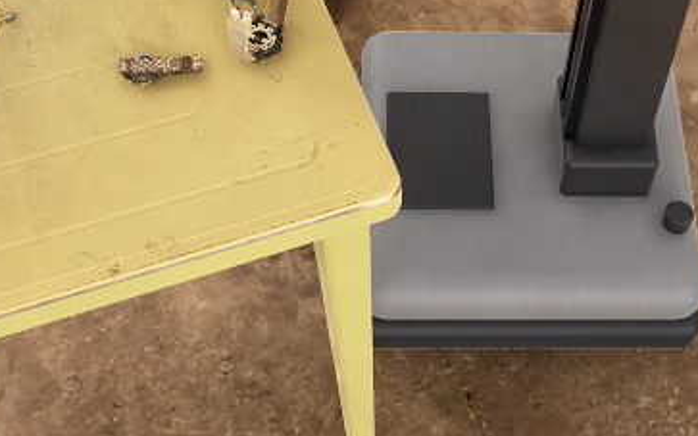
Q1. Does the gap between the lens and the point at (387, 120) exceed 4 m? Reply YES or NO.
A1. NO

Q2. the point at (125, 237) further than 0.8 m from cam
Reply YES or NO.
A2. YES

Q3. For this image, determine the depth of the point at (204, 150). In meters, please. Leave out the unit.
A3. 1.27

Q4. the camera and the brown watch near (131, 72) less than 2 m apart? Reply YES or NO.
A4. YES

Q5. Could you estimate how far the point at (164, 256) is from the camera, in meters? Leave out the unit.
A5. 1.21

